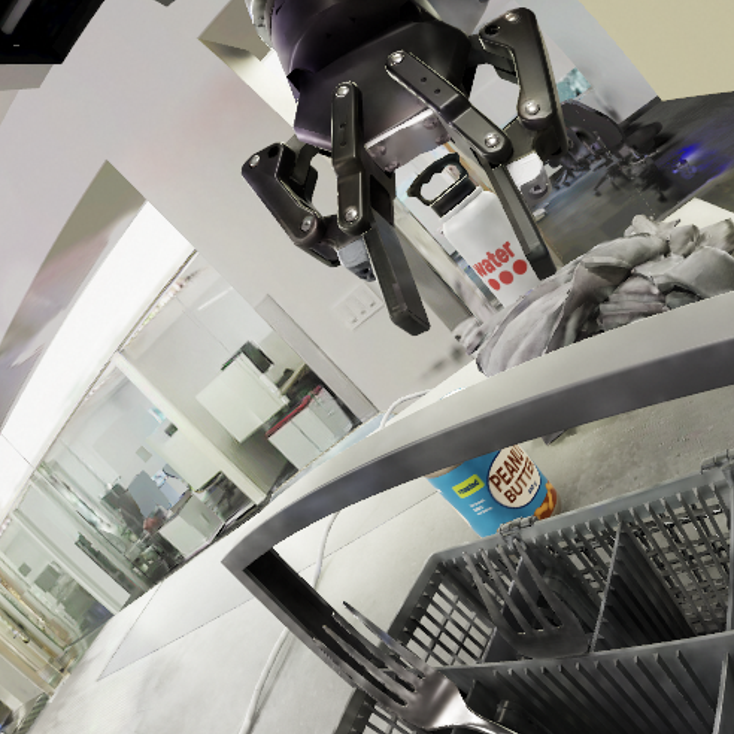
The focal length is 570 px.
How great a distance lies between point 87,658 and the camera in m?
1.29

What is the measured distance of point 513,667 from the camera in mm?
176

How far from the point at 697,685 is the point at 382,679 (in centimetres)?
11.2

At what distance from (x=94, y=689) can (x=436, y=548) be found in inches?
37.28

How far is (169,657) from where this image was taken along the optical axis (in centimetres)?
82.7

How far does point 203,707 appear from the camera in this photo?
584mm

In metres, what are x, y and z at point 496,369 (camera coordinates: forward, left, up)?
(0.568, -0.130, -0.001)

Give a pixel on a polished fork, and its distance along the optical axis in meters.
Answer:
[440, 700], 0.186 meters

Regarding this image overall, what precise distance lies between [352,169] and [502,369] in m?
0.39

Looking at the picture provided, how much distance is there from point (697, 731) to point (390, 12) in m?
0.30

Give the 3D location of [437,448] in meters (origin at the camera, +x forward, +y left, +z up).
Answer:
(0.121, -0.015, -0.017)

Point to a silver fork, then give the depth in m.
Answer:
[546,643], 0.148 m

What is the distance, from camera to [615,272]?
541 millimetres

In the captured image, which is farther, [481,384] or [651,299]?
[651,299]

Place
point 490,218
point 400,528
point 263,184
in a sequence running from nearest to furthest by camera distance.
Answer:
1. point 263,184
2. point 400,528
3. point 490,218

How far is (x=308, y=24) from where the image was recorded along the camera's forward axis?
207 millimetres

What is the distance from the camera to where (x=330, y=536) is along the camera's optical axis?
77.2 cm

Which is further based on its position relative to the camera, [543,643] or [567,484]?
[567,484]

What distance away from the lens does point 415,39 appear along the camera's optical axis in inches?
8.29
